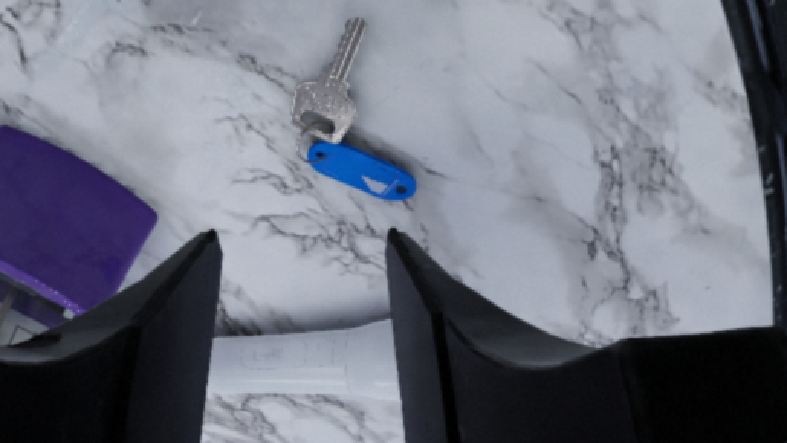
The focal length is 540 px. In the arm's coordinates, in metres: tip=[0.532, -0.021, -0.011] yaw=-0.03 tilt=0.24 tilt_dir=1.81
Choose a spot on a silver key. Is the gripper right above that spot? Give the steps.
Silver key: pixel (332, 98)
Going straight down, the gripper lands at: (322, 84)
Offset right in the image ≈ 0.004 m
Offset up in the image ≈ -0.006 m
Image right, in the arm's axes = (cos(yaw), sin(yaw)) = (cos(-0.03), sin(-0.03)) = (1.000, -0.030)
Image up, in the arm's axes = (-sin(yaw), cos(yaw)) = (0.030, 1.000)
Move = offset right × image right + offset up × image up = 0.004 × (1.000, -0.030) + (-0.006) × (0.030, 1.000) = (0.004, -0.006) m
Target = tip + move = (0.532, -0.021) + (0.004, -0.006) = (0.536, -0.027) m
Length of the move = √(0.004² + (-0.006)²) = 0.007 m
Lined up (within 0.02 m)? 0.007 < 0.02, so yes
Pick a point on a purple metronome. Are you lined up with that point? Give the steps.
Purple metronome: pixel (81, 213)
Going straight down, the gripper lands at: (322, 84)
Offset right in the image ≈ -0.105 m
Offset up in the image ≈ -0.046 m
Image right, in the arm's axes = (cos(yaw), sin(yaw)) = (cos(-0.03), sin(-0.03)) = (1.000, -0.030)
Image up, in the arm's axes = (-sin(yaw), cos(yaw)) = (0.030, 1.000)
Move = offset right × image right + offset up × image up = -0.105 × (1.000, -0.030) + (-0.046) × (0.030, 1.000) = (-0.106, -0.043) m
Target = tip + move = (0.532, -0.021) + (-0.106, -0.043) = (0.426, -0.064) m
Length of the move = √((-0.106)² + (-0.043)²) = 0.114 m
Lined up (within 0.02 m)? 0.114 ≥ 0.02, so no
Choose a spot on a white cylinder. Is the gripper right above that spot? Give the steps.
White cylinder: pixel (304, 364)
Going straight down, the gripper lands at: (322, 84)
Offset right in the image ≈ -0.012 m
Offset up in the image ≈ -0.146 m
Image right, in the arm's axes = (cos(yaw), sin(yaw)) = (cos(-0.03), sin(-0.03)) = (1.000, -0.030)
Image up, in the arm's axes = (-sin(yaw), cos(yaw)) = (0.030, 1.000)
Move = offset right × image right + offset up × image up = -0.012 × (1.000, -0.030) + (-0.146) × (0.030, 1.000) = (-0.016, -0.146) m
Target = tip + move = (0.532, -0.021) + (-0.016, -0.146) = (0.516, -0.167) m
Length of the move = √((-0.016)² + (-0.146)²) = 0.147 m
Lined up (within 0.02 m)? 0.147 ≥ 0.02, so no
